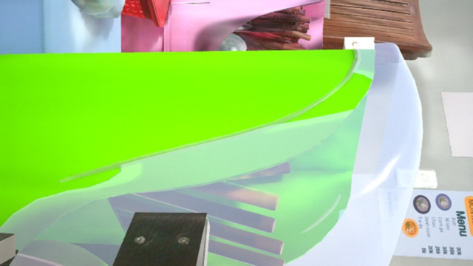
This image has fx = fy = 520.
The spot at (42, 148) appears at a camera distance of 217 millimetres.
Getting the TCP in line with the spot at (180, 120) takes 43 millimetres right and 13 millimetres down.
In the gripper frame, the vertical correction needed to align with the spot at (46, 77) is 5 millimetres up.
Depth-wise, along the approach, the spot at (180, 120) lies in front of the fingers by 64 millimetres.
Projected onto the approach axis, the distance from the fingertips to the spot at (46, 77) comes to 79 millimetres.
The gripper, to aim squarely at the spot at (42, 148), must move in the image down.
